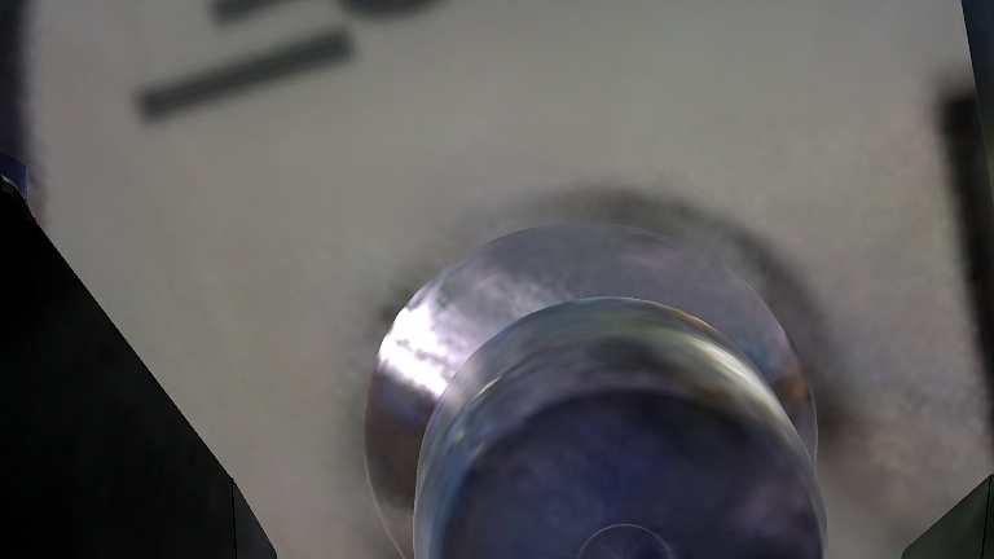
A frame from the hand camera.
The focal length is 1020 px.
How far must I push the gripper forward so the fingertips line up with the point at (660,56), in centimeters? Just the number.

4

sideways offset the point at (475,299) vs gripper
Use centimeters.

1 to the left

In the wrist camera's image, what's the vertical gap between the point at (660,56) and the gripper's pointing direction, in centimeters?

4 up

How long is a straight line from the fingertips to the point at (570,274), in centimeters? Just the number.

4

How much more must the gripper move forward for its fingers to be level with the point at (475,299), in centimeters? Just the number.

4

